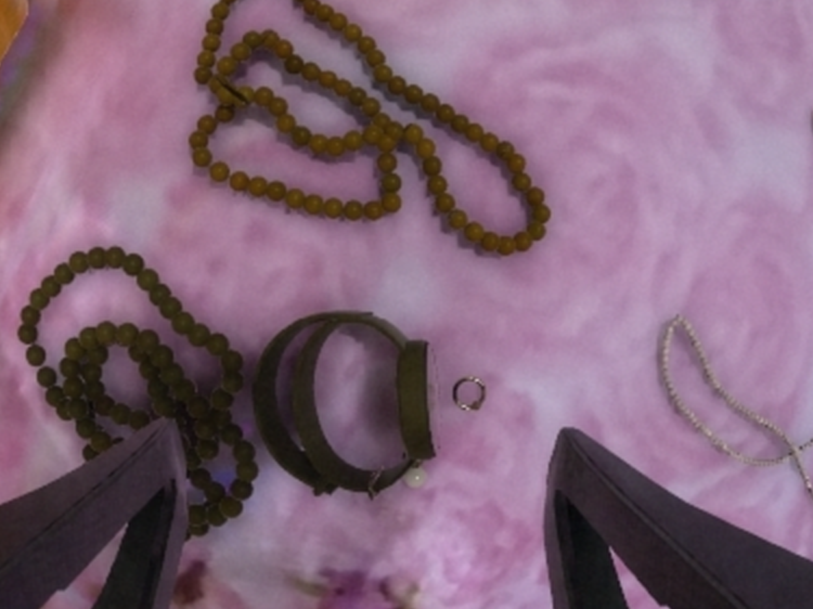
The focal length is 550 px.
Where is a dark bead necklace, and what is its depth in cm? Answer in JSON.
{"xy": [155, 371], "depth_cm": 18.1}
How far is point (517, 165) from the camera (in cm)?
19.4
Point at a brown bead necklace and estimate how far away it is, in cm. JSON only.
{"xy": [228, 96], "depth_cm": 18.4}
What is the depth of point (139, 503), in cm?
7.7
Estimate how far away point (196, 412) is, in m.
0.180
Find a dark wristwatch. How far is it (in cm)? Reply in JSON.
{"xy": [423, 423], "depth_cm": 15.4}
